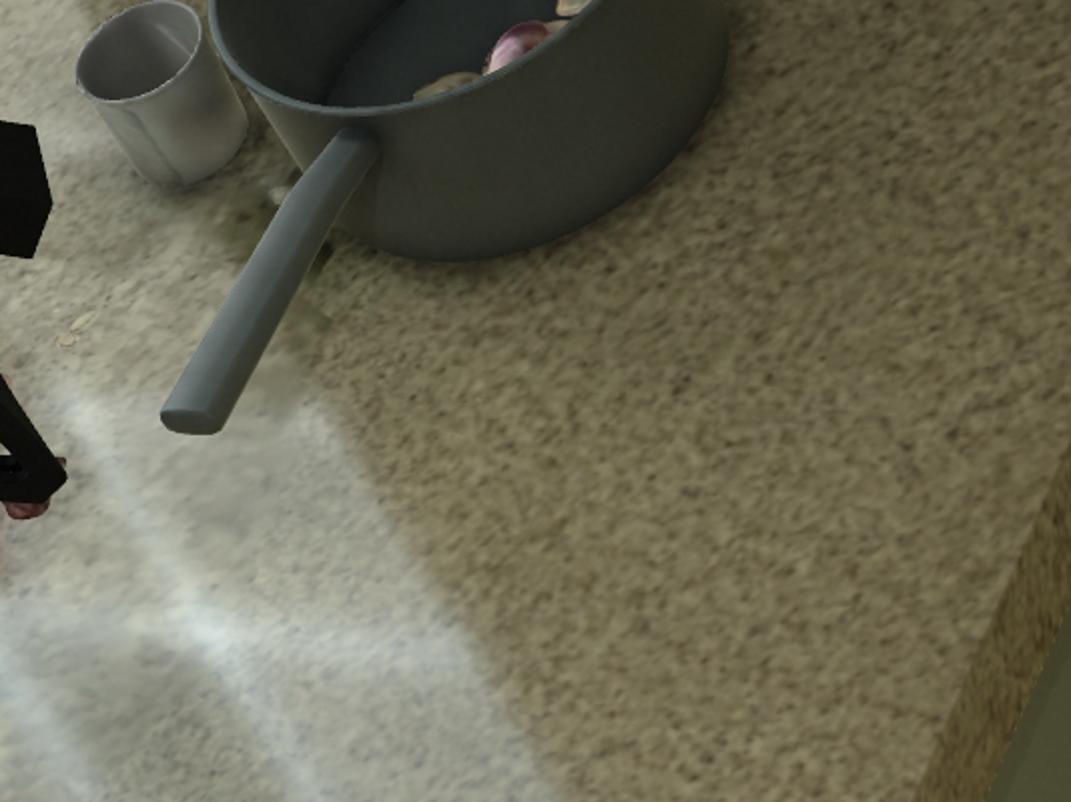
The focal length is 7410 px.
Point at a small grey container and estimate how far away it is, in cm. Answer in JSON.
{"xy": [187, 95], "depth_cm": 267.0}
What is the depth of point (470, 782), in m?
2.445
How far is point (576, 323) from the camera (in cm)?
256.6
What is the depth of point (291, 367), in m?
2.612
